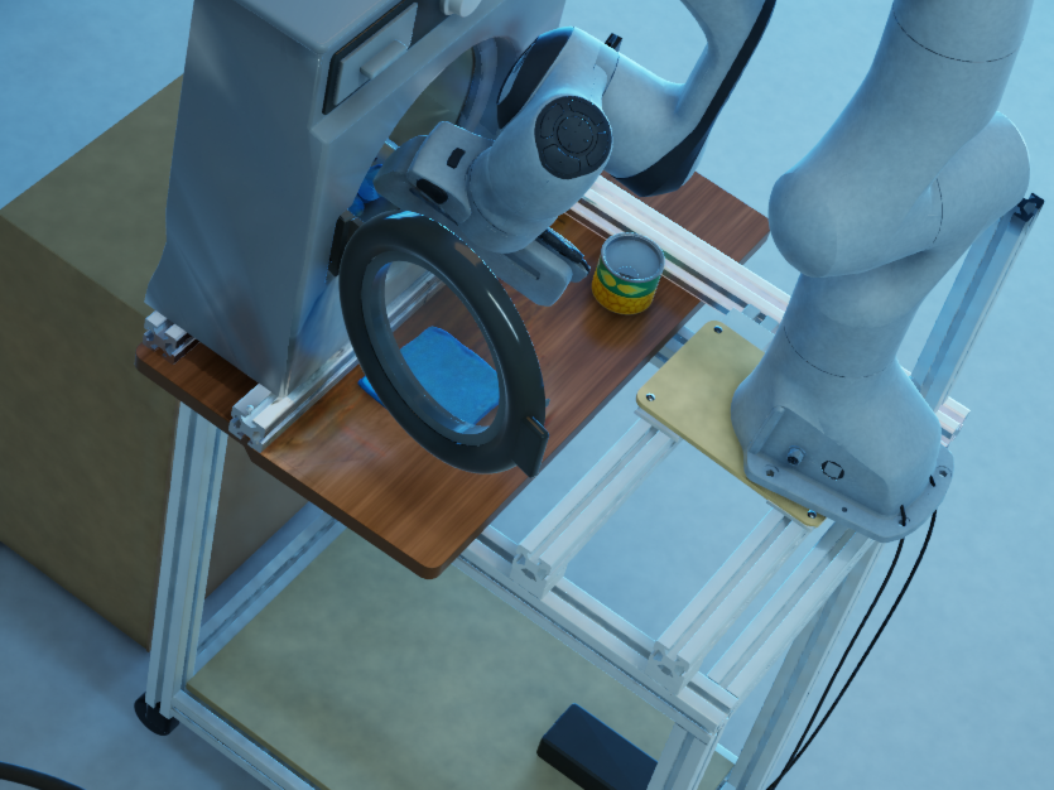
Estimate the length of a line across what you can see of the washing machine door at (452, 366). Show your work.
True size ≈ 24.4 cm
Opposite edges: (377, 215), (505, 470)
Size in the image = √((505 - 377)² + (470 - 215)²) = 285 px
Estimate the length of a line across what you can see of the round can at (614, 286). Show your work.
True size ≈ 6.2 cm
Opposite edges: (593, 279), (652, 298)
Size in the image = √((652 - 593)² + (298 - 279)²) = 62 px
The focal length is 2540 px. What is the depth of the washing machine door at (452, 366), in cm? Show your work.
Depth = focal length · true size / size in the image = 2540 · 24.4 / 285 = 217.5 cm
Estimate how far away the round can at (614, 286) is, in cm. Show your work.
Depth = focal length · true size / size in the image = 2540 · 6.2 / 62 = 254.0 cm
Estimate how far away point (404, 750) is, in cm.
289.8
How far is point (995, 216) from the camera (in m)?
2.223
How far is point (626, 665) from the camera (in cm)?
233.5
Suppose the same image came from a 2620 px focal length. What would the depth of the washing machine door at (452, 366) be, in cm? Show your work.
Depth = focal length · true size / size in the image = 2620 · 24.4 / 285 = 224.3 cm
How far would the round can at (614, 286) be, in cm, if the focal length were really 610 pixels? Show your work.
Depth = focal length · true size / size in the image = 610 · 6.2 / 62 = 61.0 cm
